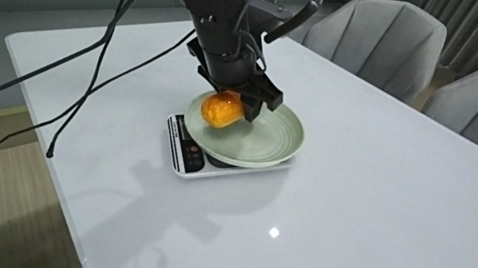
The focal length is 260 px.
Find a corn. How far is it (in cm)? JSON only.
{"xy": [233, 109], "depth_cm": 37.0}
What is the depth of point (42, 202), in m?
1.114
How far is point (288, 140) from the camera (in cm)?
43.9
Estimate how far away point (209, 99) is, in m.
0.364
